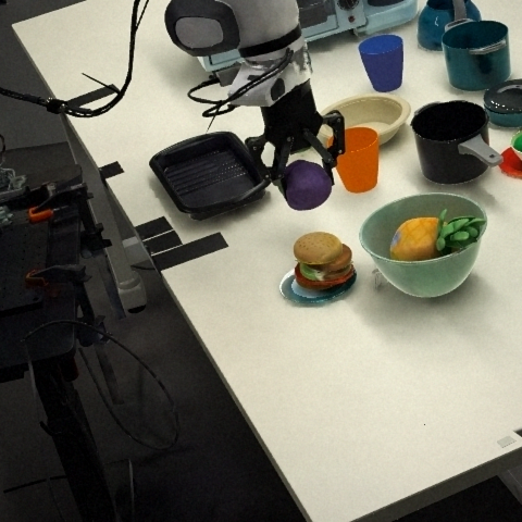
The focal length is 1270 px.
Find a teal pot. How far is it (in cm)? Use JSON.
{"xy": [481, 52], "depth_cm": 207.5}
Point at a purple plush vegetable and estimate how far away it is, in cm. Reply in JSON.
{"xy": [310, 189], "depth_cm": 176.6}
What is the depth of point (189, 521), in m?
2.54
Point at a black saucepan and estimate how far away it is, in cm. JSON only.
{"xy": [444, 157], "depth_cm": 186.5}
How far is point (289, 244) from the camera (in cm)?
185.0
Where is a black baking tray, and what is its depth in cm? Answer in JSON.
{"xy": [198, 179], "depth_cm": 206.2}
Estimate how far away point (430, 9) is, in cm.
228.9
